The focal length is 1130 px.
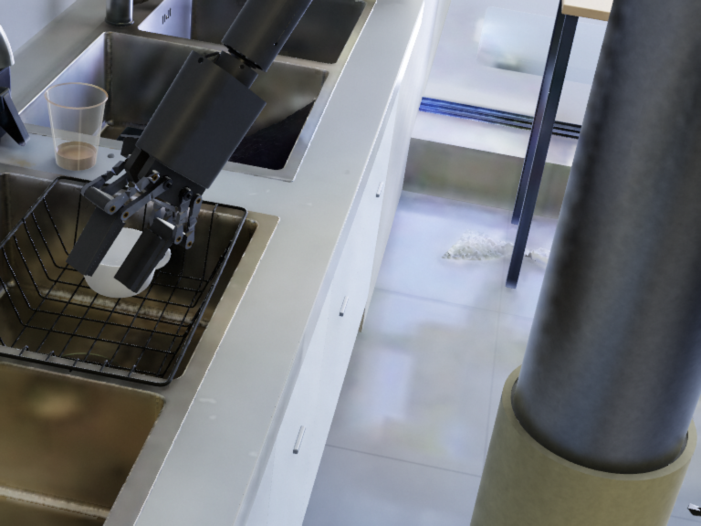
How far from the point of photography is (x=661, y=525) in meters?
0.893

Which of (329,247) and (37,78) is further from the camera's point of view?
(37,78)

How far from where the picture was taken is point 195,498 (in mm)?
984

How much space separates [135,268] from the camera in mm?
1009

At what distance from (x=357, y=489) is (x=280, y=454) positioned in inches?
31.98

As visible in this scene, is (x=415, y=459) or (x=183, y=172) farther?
(x=415, y=459)

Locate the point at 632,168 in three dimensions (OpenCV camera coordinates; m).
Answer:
(0.183, -0.061, 0.730)

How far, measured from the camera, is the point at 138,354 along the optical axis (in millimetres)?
1422

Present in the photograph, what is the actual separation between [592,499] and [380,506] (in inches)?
52.45

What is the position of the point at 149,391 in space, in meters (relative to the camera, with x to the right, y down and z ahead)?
(-0.196, 0.125, 1.096)

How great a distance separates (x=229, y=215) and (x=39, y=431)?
0.384m

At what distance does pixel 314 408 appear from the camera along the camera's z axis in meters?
1.743

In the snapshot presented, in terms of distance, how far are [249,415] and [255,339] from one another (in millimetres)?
125

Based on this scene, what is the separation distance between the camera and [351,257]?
190.1 cm

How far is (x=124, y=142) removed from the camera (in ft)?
3.236

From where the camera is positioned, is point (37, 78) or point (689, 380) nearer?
point (689, 380)

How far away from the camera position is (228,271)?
144.3 cm
